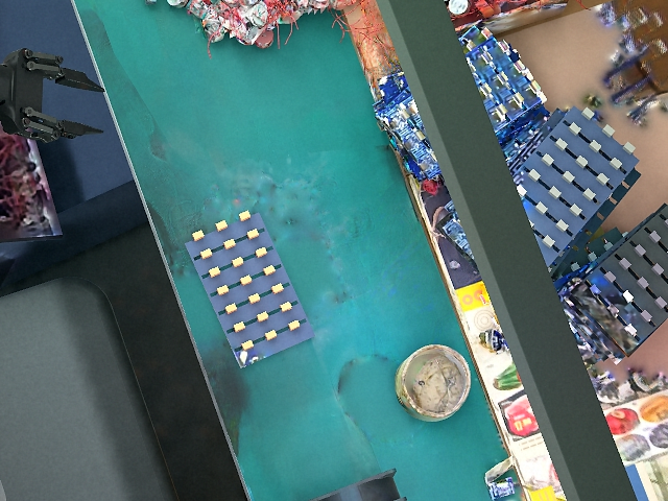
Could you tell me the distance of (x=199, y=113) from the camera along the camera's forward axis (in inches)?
110.29

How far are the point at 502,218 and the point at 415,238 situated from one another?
35.83 inches

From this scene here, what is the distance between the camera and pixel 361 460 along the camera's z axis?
272.3cm

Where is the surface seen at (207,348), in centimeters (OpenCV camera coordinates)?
(-14.9, 11.5, 273.8)

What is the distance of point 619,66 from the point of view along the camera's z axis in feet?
9.283

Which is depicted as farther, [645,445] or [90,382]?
[90,382]

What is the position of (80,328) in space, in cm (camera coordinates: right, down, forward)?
(-35.1, 10.8, 323.1)

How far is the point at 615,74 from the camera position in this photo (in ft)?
9.274

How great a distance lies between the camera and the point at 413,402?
269.7 centimetres

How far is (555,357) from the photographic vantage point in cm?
185.5

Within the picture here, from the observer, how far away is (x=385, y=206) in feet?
9.162

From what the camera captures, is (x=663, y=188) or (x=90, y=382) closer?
(x=663, y=188)

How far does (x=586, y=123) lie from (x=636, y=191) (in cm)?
20.3

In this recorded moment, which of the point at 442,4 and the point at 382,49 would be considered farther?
the point at 382,49

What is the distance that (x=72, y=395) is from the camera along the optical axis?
3.209 meters

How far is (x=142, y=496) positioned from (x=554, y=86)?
0.838m

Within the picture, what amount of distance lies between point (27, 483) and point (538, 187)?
0.949m
